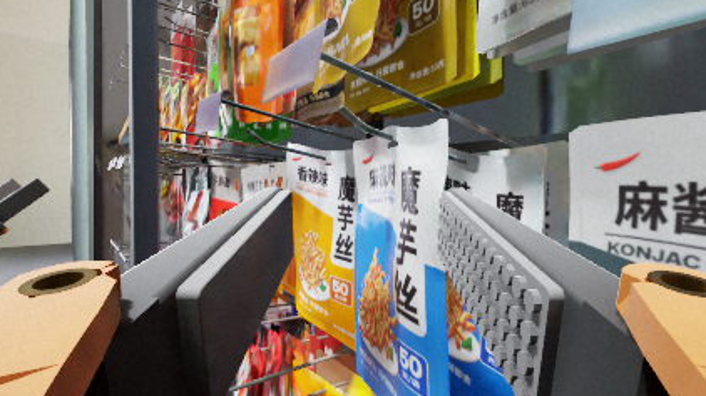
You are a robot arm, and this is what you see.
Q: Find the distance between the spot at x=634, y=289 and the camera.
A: approximately 3 cm
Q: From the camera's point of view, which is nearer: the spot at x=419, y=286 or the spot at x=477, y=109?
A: the spot at x=419, y=286
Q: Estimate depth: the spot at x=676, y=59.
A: approximately 36 cm
